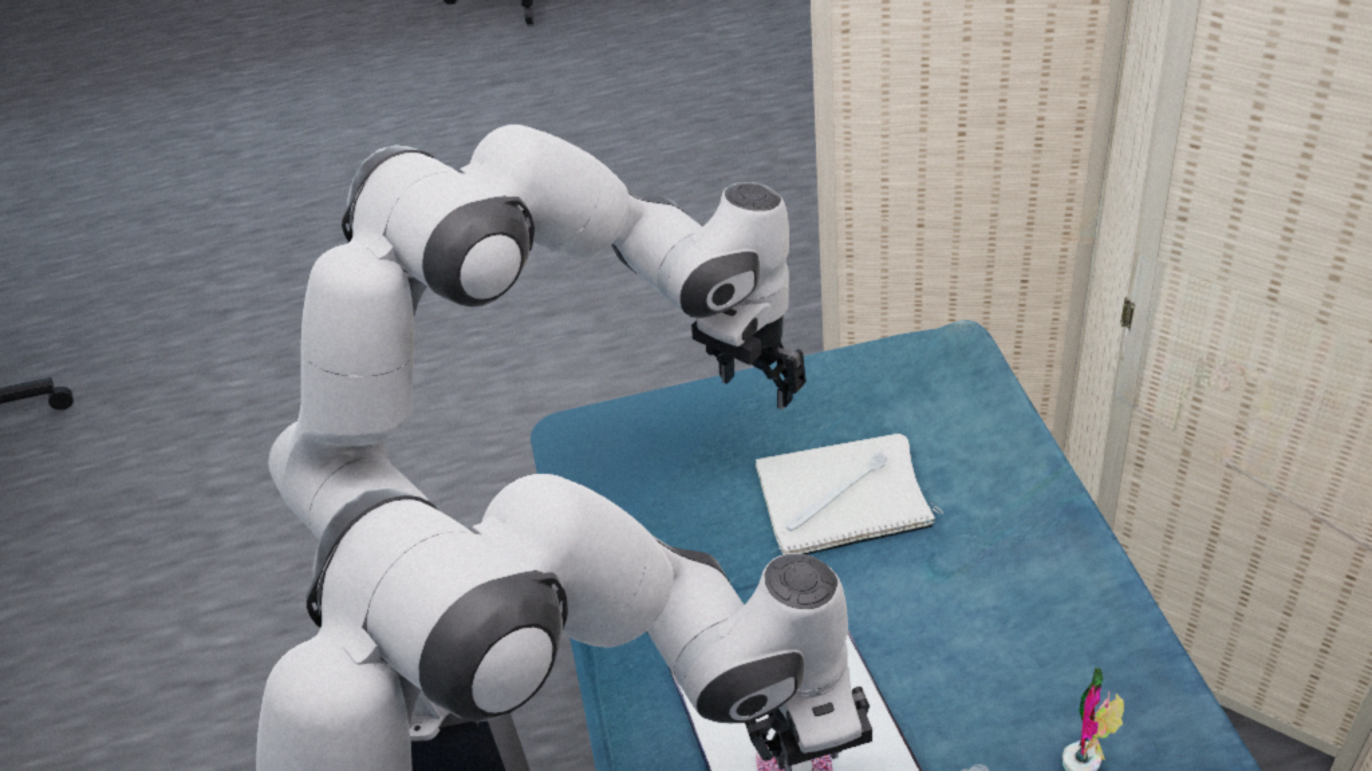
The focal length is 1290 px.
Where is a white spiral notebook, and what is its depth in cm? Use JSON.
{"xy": [860, 520], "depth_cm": 174.4}
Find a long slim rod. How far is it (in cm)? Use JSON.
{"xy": [805, 514], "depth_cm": 175.2}
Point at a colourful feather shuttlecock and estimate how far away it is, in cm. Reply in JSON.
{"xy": [1087, 755], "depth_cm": 145.5}
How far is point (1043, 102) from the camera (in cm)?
220.4
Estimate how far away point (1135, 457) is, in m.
2.031
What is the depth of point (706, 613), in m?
1.240
